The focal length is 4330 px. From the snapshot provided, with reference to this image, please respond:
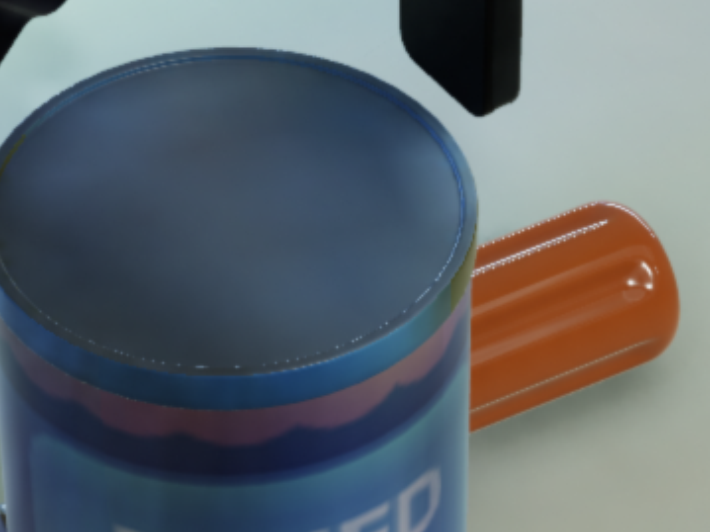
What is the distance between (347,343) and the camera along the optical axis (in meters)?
0.611

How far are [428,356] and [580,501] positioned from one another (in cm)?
13.3

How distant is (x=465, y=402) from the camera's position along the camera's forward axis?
0.648 meters

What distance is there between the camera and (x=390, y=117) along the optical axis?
647 millimetres

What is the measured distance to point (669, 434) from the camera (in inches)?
30.03

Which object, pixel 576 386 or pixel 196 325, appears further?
pixel 576 386

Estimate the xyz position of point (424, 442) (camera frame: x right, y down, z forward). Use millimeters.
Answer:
(10, 26, 634)

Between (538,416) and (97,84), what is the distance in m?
0.145

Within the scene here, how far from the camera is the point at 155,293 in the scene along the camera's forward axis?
61.9cm

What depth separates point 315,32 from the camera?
847 mm

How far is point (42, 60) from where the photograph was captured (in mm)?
841

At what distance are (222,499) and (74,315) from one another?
0.034 metres

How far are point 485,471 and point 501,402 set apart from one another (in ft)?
0.044

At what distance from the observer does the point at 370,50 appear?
843 millimetres

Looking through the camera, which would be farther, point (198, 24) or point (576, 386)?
point (198, 24)

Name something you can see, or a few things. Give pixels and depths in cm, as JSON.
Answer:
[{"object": "blue can", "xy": [190, 319], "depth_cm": 61.5}]

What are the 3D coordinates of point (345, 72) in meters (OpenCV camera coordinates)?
(-0.001, -0.029, 0.654)

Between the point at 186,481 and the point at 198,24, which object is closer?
the point at 186,481
